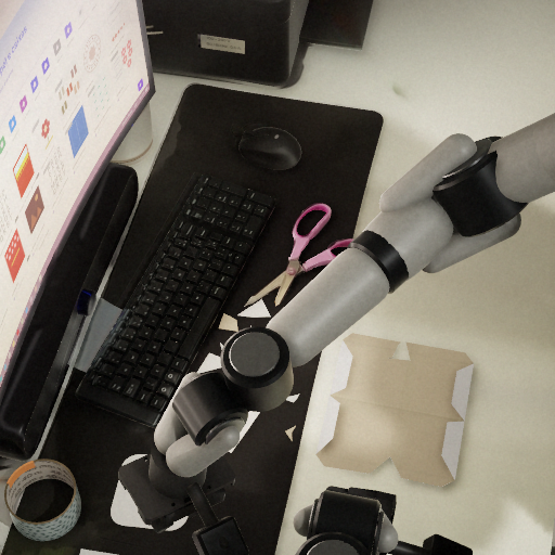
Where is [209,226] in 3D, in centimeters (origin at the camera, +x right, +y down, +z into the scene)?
(-8.6, -6.5, 158.7)

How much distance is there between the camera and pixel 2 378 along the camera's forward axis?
1.30 m

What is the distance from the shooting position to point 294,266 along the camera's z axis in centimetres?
156.1

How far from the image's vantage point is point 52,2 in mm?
1265

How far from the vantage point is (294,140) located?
165.3 cm

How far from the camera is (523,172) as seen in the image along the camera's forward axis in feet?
3.83

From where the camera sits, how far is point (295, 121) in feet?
5.60

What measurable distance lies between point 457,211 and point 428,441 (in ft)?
1.10

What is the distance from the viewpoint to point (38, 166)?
1314 mm

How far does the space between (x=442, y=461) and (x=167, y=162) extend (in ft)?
1.81

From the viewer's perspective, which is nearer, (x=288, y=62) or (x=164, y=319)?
(x=164, y=319)

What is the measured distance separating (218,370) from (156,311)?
10.5 centimetres

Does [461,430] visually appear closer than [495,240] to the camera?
No

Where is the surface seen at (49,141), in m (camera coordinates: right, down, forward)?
(-0.242, -0.144, 1.330)

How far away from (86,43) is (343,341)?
46.0 centimetres

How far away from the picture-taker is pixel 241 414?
1167 mm

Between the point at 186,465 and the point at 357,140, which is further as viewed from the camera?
the point at 357,140
